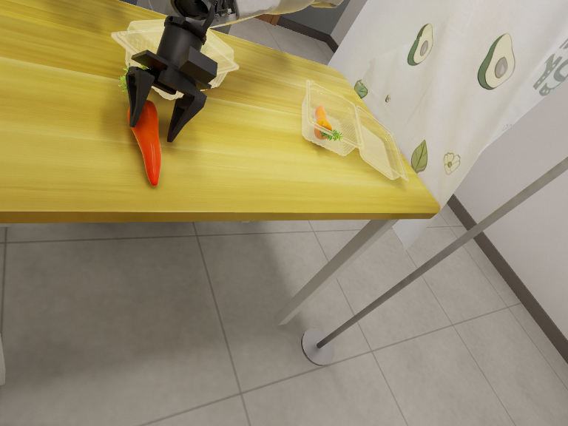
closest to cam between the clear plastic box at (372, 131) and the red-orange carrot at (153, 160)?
the red-orange carrot

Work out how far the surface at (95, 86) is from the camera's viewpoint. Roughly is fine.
0.59 m

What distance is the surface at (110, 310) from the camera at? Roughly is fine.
1.10 m

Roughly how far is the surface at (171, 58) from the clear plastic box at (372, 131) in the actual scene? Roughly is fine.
0.60 m

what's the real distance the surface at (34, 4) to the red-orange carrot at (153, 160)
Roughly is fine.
0.43 m

